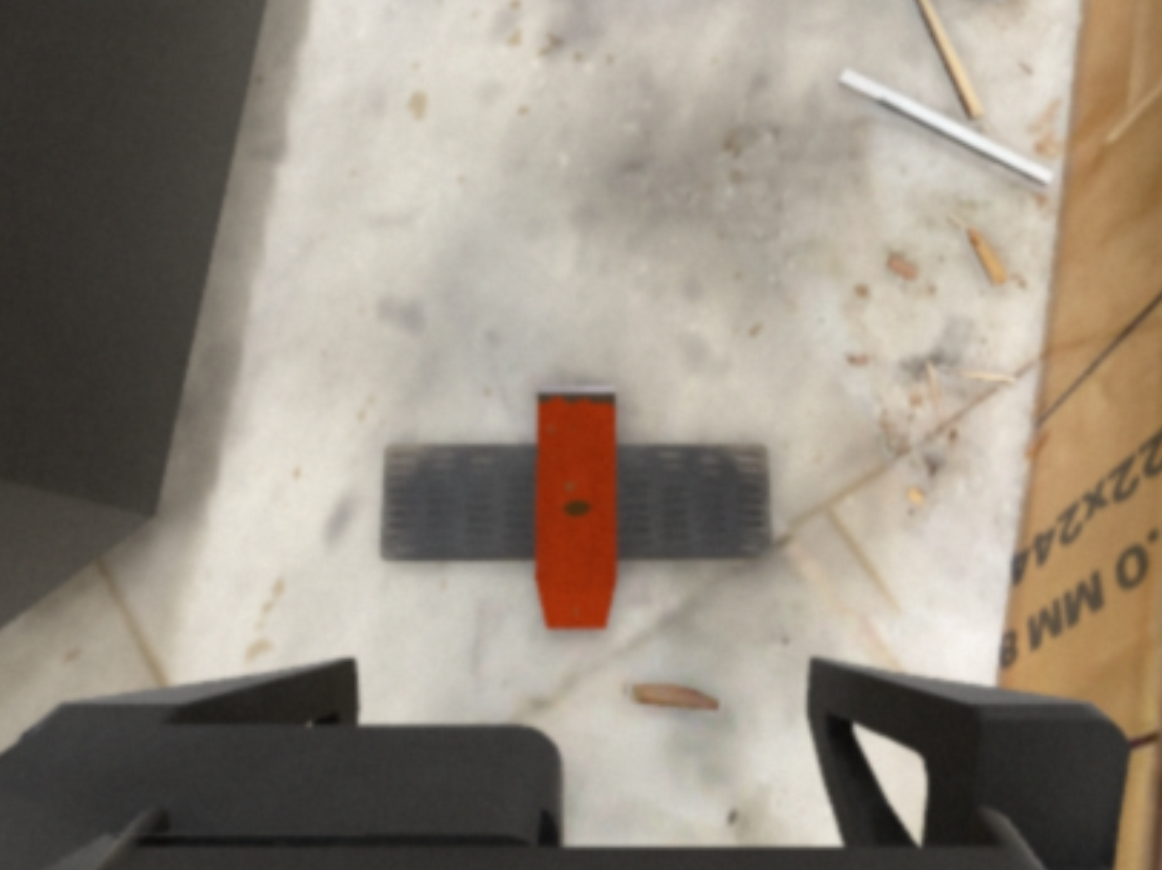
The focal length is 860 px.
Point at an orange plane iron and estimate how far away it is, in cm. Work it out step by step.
Pixel: (582, 539)
Edge pixels: (576, 387), (576, 629)
Size in the image = 629 - 387 = 242 px
Actual size: about 10.3 cm
Distance from the camera = focal length * actual size / size in the image = 860 * 10.3 / 242 = 36.6 cm
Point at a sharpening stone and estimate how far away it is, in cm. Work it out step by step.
Pixel: (714, 513)
Edge pixels: (616, 502), (769, 502)
Size in the image = 769 - 616 = 153 px
Actual size: about 6.6 cm
Distance from the camera = focal length * actual size / size in the image = 860 * 6.6 / 153 = 37.1 cm
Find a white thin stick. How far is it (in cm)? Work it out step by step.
Pixel: (1043, 176)
Edge pixels: (841, 75), (1050, 180)
Size in the image = sqrt((1050 - 841)^2 + (180 - 75)^2) = 234 px
Actual size: about 10.9 cm
Distance from the camera = focal length * actual size / size in the image = 860 * 10.9 / 234 = 40.1 cm
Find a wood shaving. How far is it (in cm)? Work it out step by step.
Pixel: (662, 696)
Edge pixels: (632, 692), (717, 699)
Size in the image = sqrt((717 - 632)^2 + (699 - 692)^2) = 85 px
Actual size: about 3.5 cm
Distance from the camera = focal length * actual size / size in the image = 860 * 3.5 / 85 = 35.4 cm
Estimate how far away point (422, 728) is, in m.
0.110
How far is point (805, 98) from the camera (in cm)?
41.1
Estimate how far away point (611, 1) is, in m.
0.421
